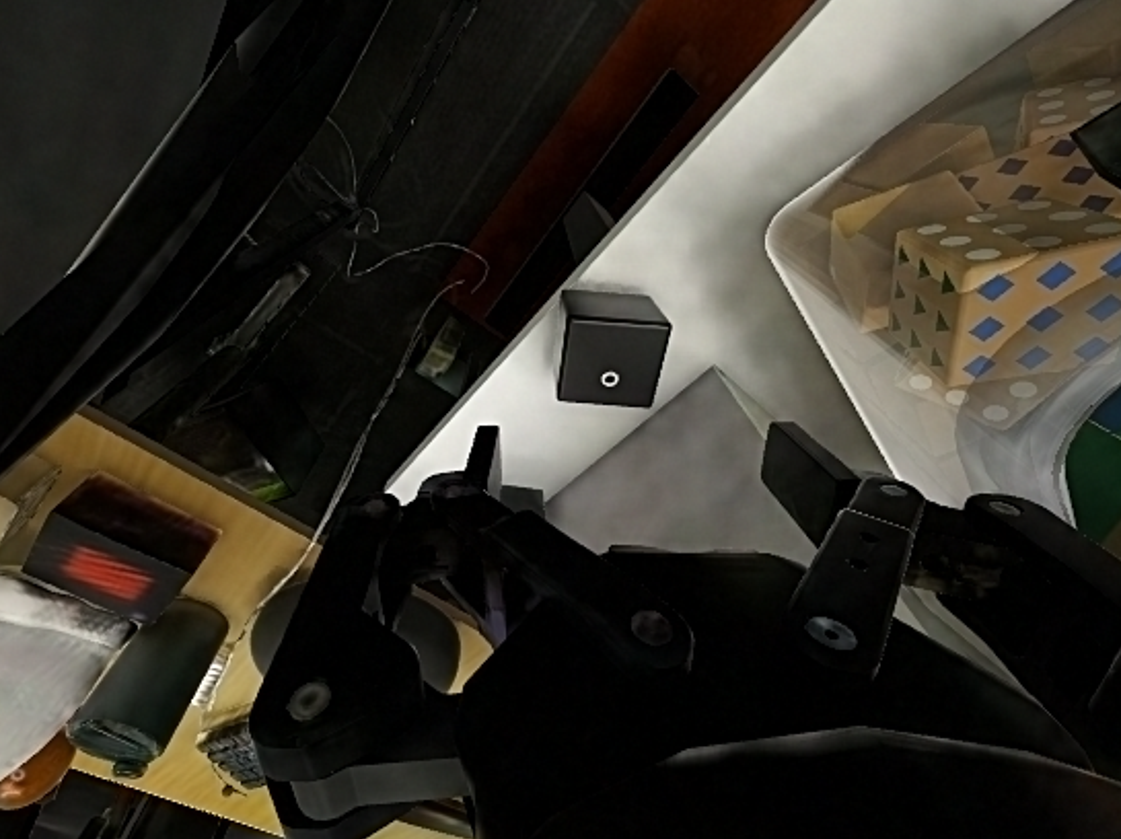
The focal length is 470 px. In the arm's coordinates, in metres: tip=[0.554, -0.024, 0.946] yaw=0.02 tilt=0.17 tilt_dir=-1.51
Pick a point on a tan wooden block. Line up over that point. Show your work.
Tan wooden block: at (866, 208)
Where the gripper would land: (547, 160)
Gap right in the image ~ 0.157 m
Gap up in the image ~ 0.040 m, ignoring height (the point only appears below the landing spot because of the viewpoint)
Image right, in the arm's axes = (cos(yaw), sin(yaw)) = (cos(0.02), sin(0.02)) = (1.000, 0.020)
Image up, in the arm's axes = (-sin(yaw), cos(yaw)) = (-0.020, 1.000)
Move = gap right * image right + gap up * image up = 0.157 * (1.000, 0.020) + 0.040 * (-0.020, 1.000) = (0.156, 0.043) m
New position = tip + move = (0.554, -0.024) + (0.156, 0.043) = (0.710, 0.019) m
Distance to move = sqrt(0.156**2 + 0.043**2) = 0.162 m
Lined up to begin with (within 0.02 m)? 0.162 >= 0.02, so no
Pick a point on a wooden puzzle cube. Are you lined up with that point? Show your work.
Wooden puzzle cube: at (986, 247)
Where the gripper would land: (547, 160)
Gap right in the image ~ 0.149 m
Gap up in the image ~ 0.042 m, ignoring height (the point only appears below the landing spot because of the viewpoint)
Image right, in the arm's axes = (cos(yaw), sin(yaw)) = (cos(0.02), sin(0.02)) = (1.000, 0.020)
Image up, in the arm's axes = (-sin(yaw), cos(yaw)) = (-0.020, 1.000)
Move = gap right * image right + gap up * image up = 0.149 * (1.000, 0.020) + 0.042 * (-0.020, 1.000) = (0.148, 0.045) m
New position = tip + move = (0.554, -0.024) + (0.148, 0.045) = (0.702, 0.021) m
Distance to move = sqrt(0.148**2 + 0.045**2) = 0.155 m
Lined up (within 0.02 m)? 0.155 >= 0.02, so no
